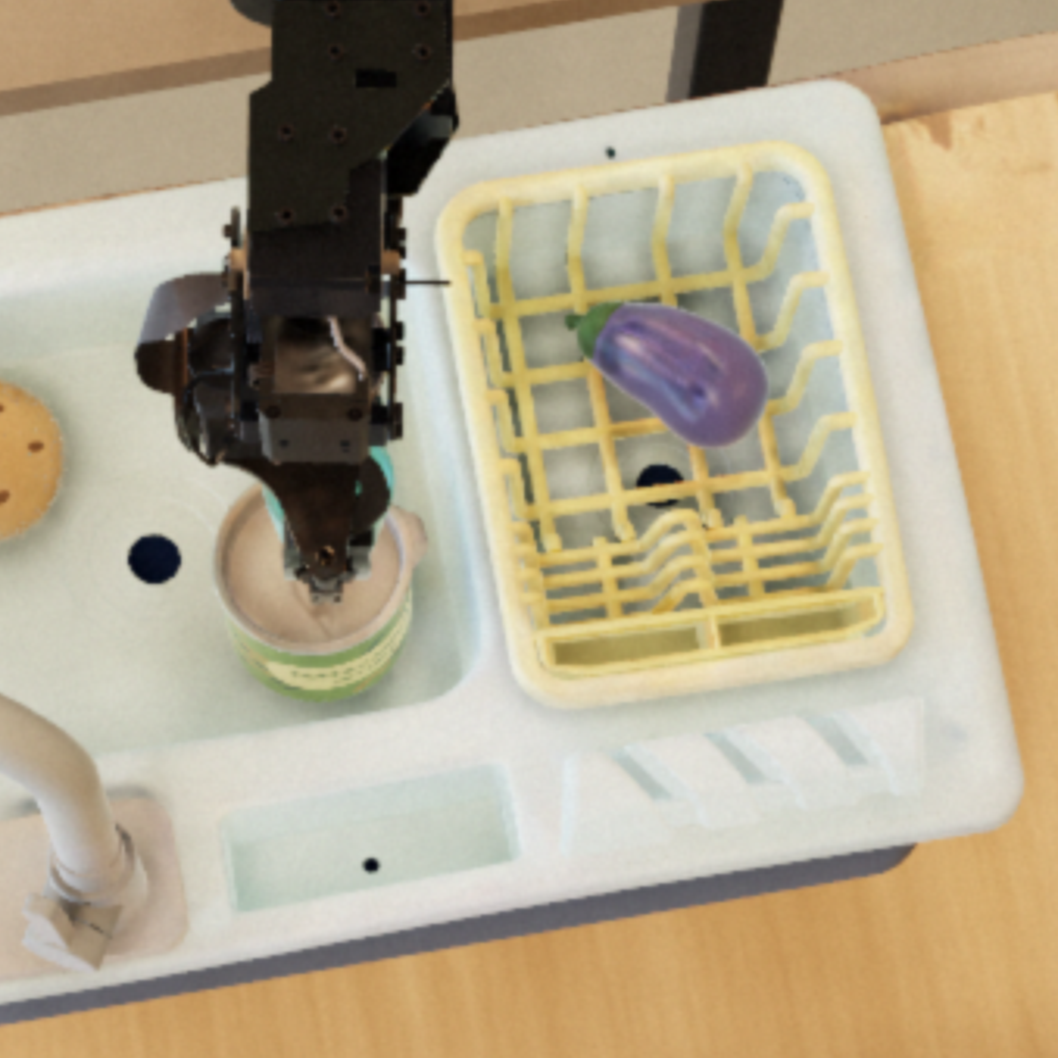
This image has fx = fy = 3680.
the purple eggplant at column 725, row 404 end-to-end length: 0.07 metres
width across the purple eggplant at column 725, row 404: 0.04 metres
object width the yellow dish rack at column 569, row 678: 0.13 metres
